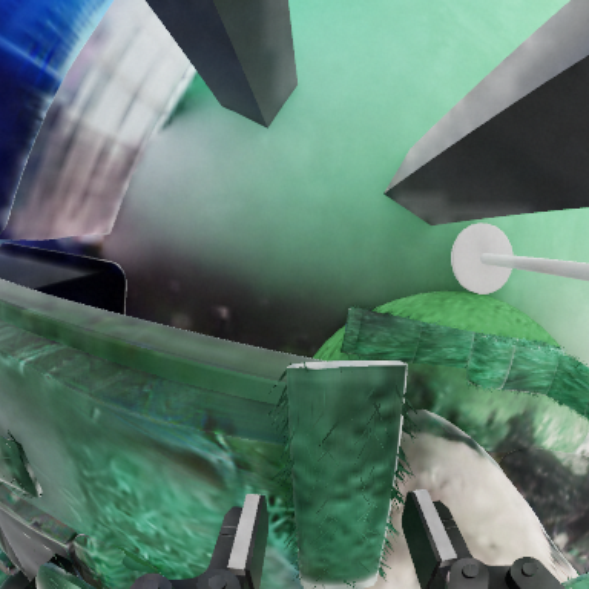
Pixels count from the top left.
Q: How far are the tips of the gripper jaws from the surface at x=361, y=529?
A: 0.029 m
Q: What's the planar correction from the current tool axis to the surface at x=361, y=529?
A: right 0.012 m and down 0.024 m
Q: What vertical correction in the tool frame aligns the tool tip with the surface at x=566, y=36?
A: up 0.270 m
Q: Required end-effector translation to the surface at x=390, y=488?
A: right 0.023 m, up 0.001 m and forward 0.014 m
